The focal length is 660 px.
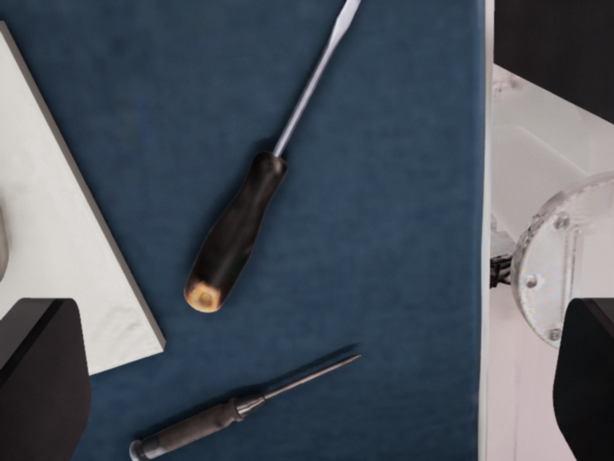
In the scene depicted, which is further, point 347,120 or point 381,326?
point 381,326

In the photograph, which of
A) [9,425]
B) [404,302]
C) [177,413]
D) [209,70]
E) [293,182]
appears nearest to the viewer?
[9,425]

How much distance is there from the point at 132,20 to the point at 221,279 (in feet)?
0.491

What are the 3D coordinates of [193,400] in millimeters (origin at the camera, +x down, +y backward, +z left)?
(115, -446, 77)

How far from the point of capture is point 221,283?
1.247 feet

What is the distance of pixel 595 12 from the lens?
1.795 ft

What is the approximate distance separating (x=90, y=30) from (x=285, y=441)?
0.295 m

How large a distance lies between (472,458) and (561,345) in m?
0.409

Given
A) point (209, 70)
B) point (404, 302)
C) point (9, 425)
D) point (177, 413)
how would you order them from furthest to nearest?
point (177, 413) > point (404, 302) > point (209, 70) > point (9, 425)

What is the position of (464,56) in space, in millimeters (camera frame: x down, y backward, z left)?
(-96, -364, -87)

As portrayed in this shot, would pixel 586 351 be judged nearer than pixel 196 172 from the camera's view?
Yes

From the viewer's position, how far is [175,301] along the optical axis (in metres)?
0.417

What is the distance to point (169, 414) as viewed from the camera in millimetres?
450

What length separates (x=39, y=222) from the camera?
15.03 inches

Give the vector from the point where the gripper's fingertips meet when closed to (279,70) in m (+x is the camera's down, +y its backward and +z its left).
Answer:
(-0.106, -0.263, 0.018)

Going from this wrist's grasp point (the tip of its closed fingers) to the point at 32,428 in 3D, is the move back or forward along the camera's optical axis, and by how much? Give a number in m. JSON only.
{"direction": "back", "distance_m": 0.020}

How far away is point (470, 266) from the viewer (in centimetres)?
41.4

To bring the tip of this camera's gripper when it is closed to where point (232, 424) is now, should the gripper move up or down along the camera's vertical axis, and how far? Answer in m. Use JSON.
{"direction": "down", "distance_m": 0.116}

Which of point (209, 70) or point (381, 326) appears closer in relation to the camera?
point (209, 70)

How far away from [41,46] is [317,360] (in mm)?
252

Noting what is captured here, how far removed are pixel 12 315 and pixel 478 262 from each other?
1.172 feet

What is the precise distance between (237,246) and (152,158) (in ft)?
0.235

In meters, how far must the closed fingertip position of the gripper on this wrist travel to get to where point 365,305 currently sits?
0.324

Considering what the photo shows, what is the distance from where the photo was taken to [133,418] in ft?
1.478

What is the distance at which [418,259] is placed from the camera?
0.411m

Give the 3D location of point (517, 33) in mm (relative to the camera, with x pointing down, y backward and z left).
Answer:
(-219, -732, -234)

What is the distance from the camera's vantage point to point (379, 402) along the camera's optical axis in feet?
1.480
